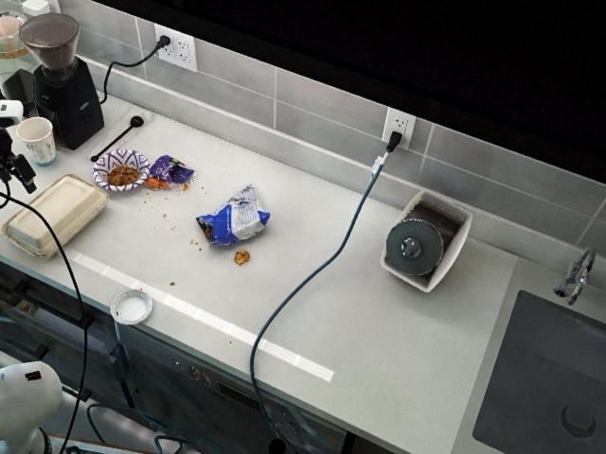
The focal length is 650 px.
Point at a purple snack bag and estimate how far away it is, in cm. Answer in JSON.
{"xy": [178, 180], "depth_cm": 170.6}
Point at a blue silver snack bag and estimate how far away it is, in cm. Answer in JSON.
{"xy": [244, 220], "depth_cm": 160.2}
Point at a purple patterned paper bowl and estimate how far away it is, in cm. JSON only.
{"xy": [113, 157], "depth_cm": 173.7}
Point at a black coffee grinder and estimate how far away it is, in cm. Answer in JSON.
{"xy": [59, 93], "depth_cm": 163.5}
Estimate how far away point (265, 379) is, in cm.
140.7
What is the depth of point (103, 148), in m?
1.79
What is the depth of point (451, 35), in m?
1.10
